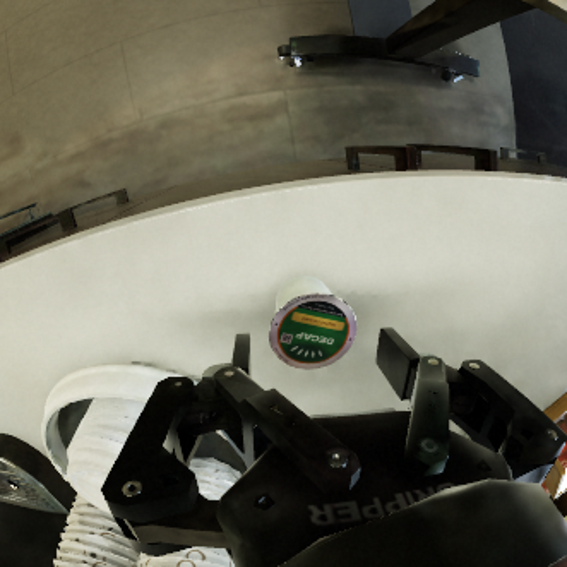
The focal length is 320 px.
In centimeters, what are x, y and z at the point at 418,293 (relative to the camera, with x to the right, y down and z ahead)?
(10.2, 0.6, 22.8)

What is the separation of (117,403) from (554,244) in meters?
0.387

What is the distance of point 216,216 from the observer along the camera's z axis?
193 mm

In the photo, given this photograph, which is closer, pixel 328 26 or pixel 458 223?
pixel 458 223

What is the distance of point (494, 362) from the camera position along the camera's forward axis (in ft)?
0.874

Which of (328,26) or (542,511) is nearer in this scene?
(542,511)

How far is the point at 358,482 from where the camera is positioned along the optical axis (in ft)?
0.218

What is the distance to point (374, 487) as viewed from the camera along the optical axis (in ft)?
0.211

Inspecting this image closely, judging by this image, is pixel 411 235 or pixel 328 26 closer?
pixel 411 235

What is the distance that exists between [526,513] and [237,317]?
20.5cm

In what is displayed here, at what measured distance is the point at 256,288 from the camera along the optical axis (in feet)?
0.703

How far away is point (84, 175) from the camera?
0.922 meters

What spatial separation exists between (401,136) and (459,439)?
3.670 ft

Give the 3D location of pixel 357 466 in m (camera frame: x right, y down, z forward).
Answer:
(0.018, 0.042, 0.064)

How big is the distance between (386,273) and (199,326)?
13.7cm

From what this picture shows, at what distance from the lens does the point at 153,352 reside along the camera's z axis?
22.6 cm

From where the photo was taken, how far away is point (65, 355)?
0.220m
